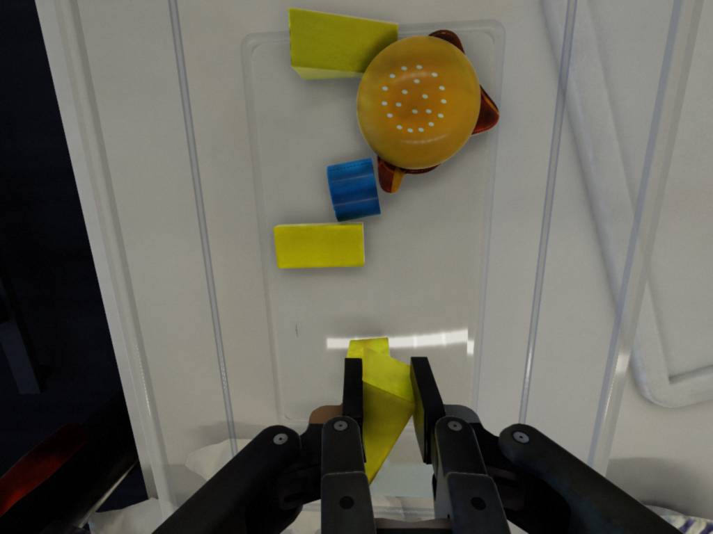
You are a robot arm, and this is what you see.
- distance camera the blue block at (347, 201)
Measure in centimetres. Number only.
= 22.2
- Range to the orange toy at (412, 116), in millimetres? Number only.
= 191
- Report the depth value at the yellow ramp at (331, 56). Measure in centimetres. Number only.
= 19.8
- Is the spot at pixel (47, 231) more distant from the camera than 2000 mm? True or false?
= False.
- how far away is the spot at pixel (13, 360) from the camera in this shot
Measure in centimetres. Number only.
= 109.0
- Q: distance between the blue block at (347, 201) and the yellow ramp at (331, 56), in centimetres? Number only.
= 8.3
